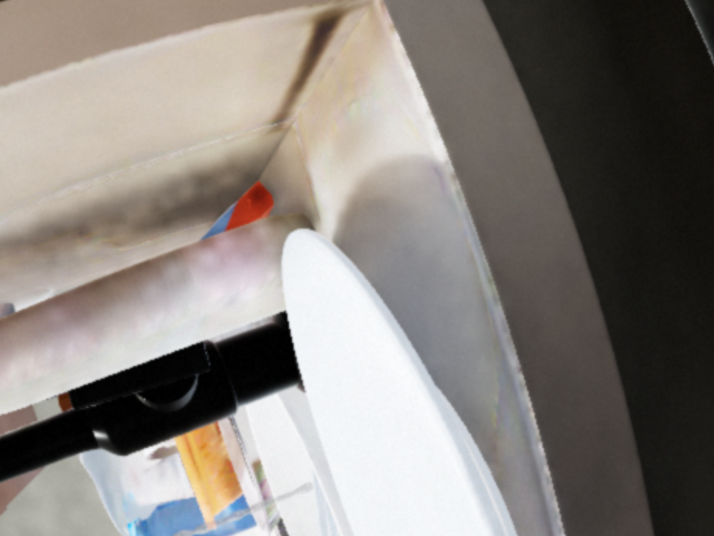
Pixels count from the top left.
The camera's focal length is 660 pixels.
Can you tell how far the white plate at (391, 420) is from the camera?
Estimated at 253mm.
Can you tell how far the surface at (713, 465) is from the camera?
Estimated at 207mm.
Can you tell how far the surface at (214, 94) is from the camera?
Estimated at 221mm.
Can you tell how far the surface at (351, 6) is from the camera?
Estimated at 189mm.
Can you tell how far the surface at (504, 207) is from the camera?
Estimated at 184mm.
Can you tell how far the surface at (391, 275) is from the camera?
Estimated at 241mm.
